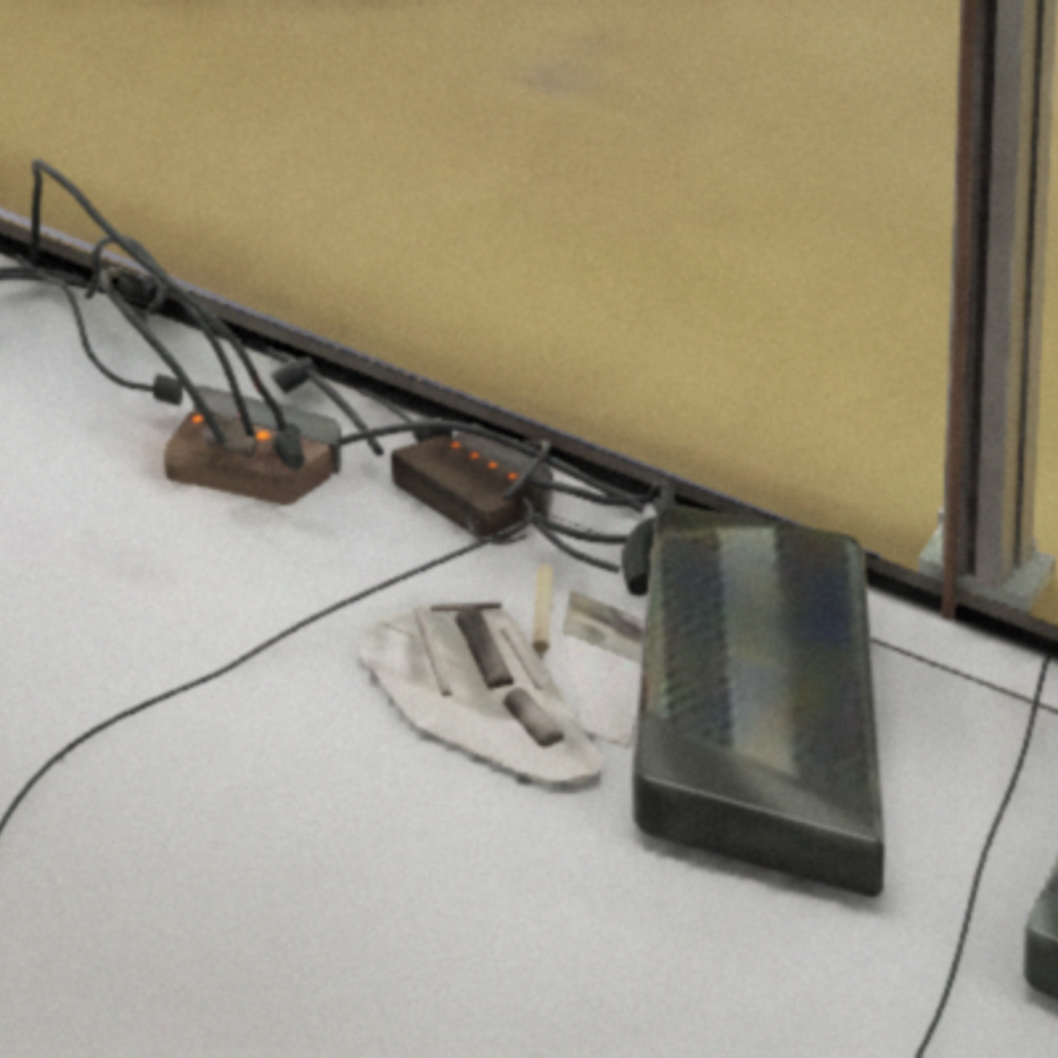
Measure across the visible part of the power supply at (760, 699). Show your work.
Physical size ≈ 13.1 cm
Endpoints: (640, 688), (875, 710)
Size in pixels = √((875 - 640)² + (710 - 688)²) = 236 px
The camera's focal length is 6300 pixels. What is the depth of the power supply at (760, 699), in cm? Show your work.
Depth = focal length · physical size / size in pixels = 6300 · 13.1 / 236 = 349.7 cm
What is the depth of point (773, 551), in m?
3.577
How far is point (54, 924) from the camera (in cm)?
339.8
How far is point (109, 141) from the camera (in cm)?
395.9
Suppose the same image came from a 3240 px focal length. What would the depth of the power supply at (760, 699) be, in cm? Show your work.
Depth = focal length · physical size / size in pixels = 3240 · 13.1 / 236 = 179.8 cm
